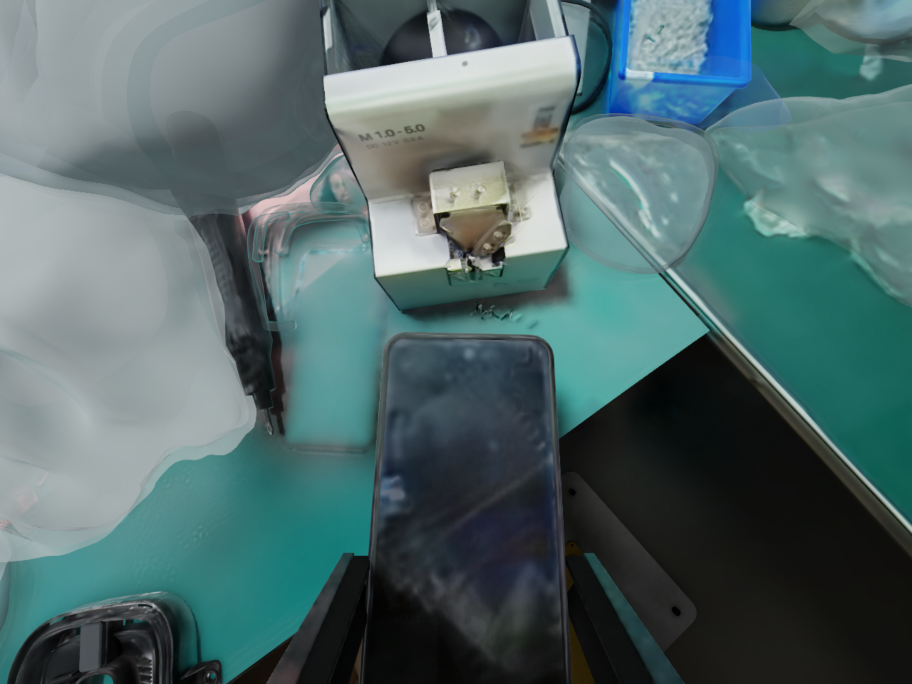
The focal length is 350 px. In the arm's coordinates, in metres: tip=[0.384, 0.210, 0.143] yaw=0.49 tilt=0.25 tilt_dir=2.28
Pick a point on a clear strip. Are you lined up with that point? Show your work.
Clear strip: at (349, 209)
Going straight down, the gripper lands at: (471, 496)
Gap right in the image ≈ -0.101 m
Gap up in the image ≈ 0.233 m
Image right, in the arm's axes = (cos(yaw), sin(yaw)) = (cos(0.49), sin(0.49)) = (0.882, 0.471)
Image up, in the arm's axes = (-sin(yaw), cos(yaw)) = (-0.471, 0.882)
Move = gap right × image right + gap up × image up = -0.101 × (0.882, 0.471) + 0.233 × (-0.471, 0.882) = (-0.199, 0.158) m
Target = tip + move = (0.384, 0.210) + (-0.199, 0.158) = (0.185, 0.368) m
Length of the move = √((-0.199)² + 0.158²) = 0.254 m
Lined up (within 0.02 m)? 0.254 ≥ 0.02, so no
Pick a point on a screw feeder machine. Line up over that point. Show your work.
Screw feeder machine: at (425, 159)
Going straight down, the gripper lands at: (471, 496)
Gap right in the image ≈ -0.023 m
Gap up in the image ≈ 0.207 m
Image right, in the arm's axes = (cos(yaw), sin(yaw)) = (cos(0.49), sin(0.49)) = (0.882, 0.471)
Image up, in the arm's axes = (-sin(yaw), cos(yaw)) = (-0.471, 0.882)
Move = gap right × image right + gap up × image up = -0.023 × (0.882, 0.471) + 0.207 × (-0.471, 0.882) = (-0.118, 0.172) m
Target = tip + move = (0.384, 0.210) + (-0.118, 0.172) = (0.266, 0.382) m
Length of the move = √((-0.118)² + 0.172²) = 0.209 m
Lined up before the move (within 0.02 m)? 0.209 ≥ 0.02, so no
